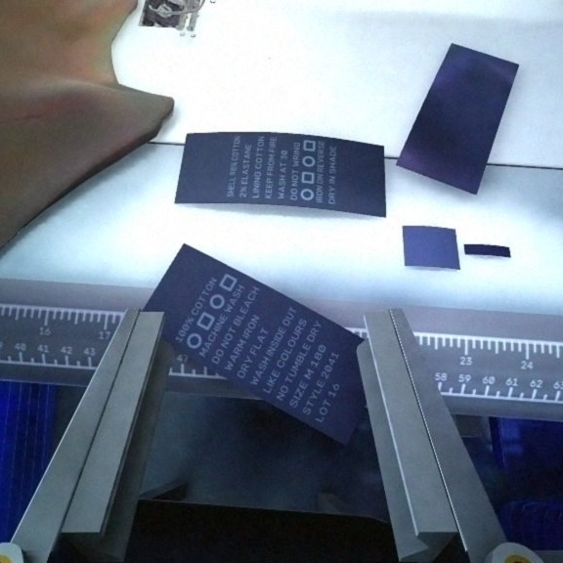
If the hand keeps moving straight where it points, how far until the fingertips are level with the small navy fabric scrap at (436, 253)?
44 millimeters
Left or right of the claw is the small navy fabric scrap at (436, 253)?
right
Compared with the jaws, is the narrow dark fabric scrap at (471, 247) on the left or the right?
right
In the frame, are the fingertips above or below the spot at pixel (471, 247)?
below
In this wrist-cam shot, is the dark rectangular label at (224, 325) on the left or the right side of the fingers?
left
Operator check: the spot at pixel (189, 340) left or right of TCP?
left
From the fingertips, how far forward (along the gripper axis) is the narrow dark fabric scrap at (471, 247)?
48 millimeters
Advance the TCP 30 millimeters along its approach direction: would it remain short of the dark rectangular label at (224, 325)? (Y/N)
N
